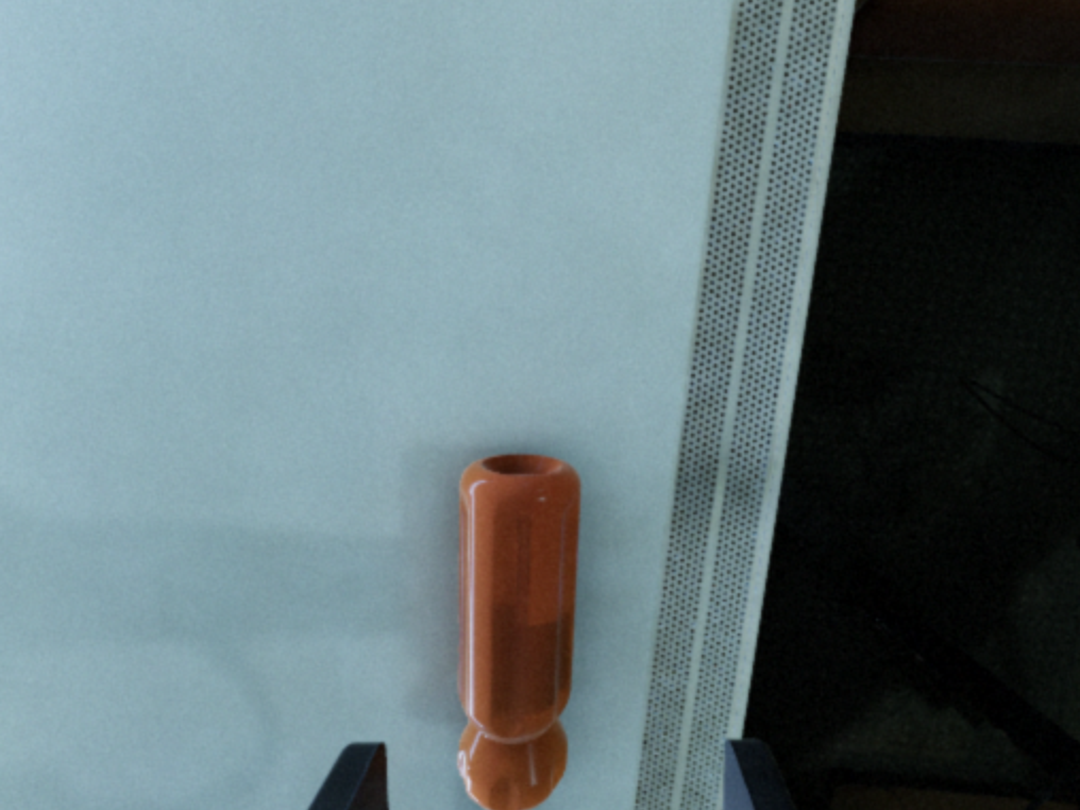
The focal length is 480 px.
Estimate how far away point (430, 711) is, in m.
0.145
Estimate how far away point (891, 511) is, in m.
0.934
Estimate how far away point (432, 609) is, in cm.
14.1
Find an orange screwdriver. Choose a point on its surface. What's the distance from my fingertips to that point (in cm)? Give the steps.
Where the fingertips would meet: pixel (557, 762), depth ≈ 9.1 cm
Orange screwdriver: pixel (504, 743), depth ≈ 11.8 cm
Ahead = object depth - fingertip depth = 11.8 - 9.1 = 2.7 cm
Right of the fingertips ≈ -1.4 cm
Down from the fingertips ≈ 1.6 cm
Distance = √(ahead² + right² + down²) = √(2.7² + (-1.4)² + 1.6²) = 3.4 cm
